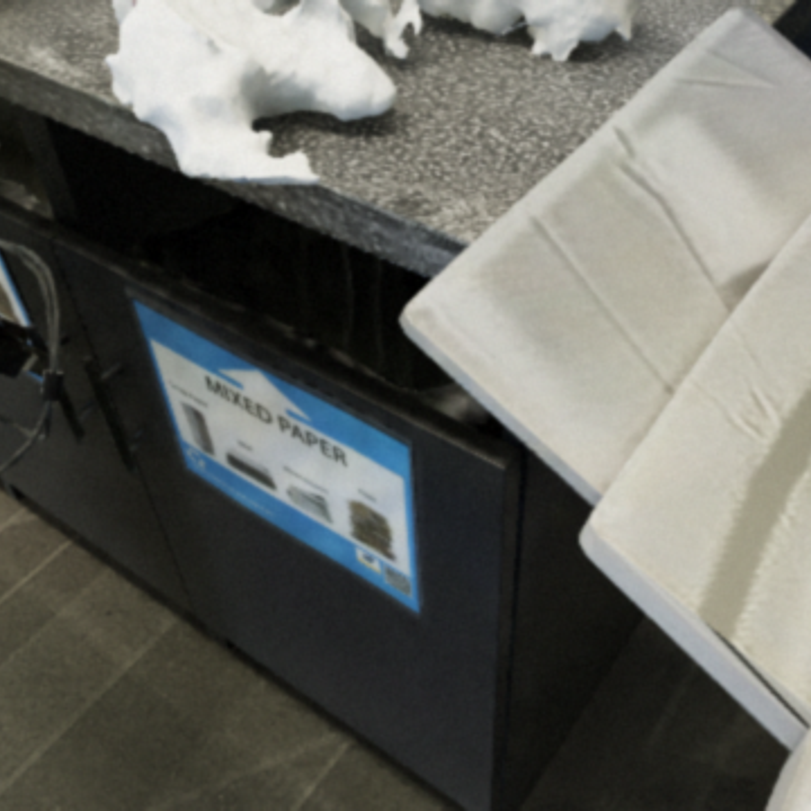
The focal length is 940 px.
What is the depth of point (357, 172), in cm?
52.3
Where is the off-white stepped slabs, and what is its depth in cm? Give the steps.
Location: (674, 183)
Edges: (568, 157), (734, 310)
Size in the image = sqrt((734 - 568)^2 + (310 - 157)^2) = 226 px
Physical size ≈ 9.4 cm
Depth = focal length * physical size / size in the image = 940 * 9.4 / 226 = 39.1 cm
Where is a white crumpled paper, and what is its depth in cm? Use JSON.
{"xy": [228, 75], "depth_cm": 49.3}
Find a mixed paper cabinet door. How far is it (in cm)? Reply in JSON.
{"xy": [266, 535], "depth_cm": 91.1}
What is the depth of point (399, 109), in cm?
56.8
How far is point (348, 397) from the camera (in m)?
0.663
